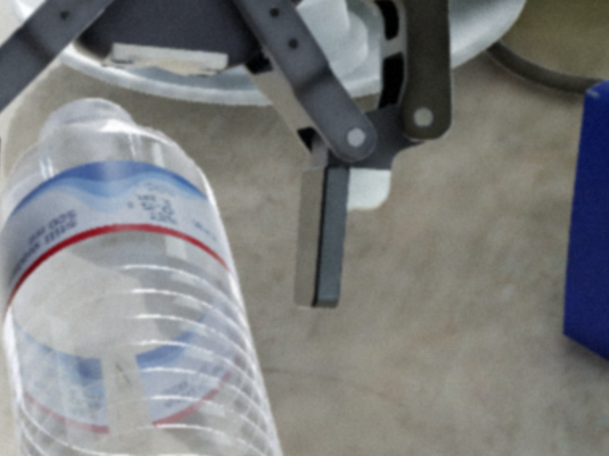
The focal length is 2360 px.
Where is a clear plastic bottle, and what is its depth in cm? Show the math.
Location: (123, 428)
Endpoints: (12, 413), (263, 384)
Apparent size = √((263 − 12)² + (413 − 384)²) = 253 px
True size ≈ 6.1 cm
Distance from the camera = focal length × true size ÷ apparent size = 2360 × 6.1 ÷ 253 = 56.9 cm
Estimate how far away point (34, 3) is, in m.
0.788
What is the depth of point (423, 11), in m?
0.616
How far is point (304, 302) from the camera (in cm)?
62.5
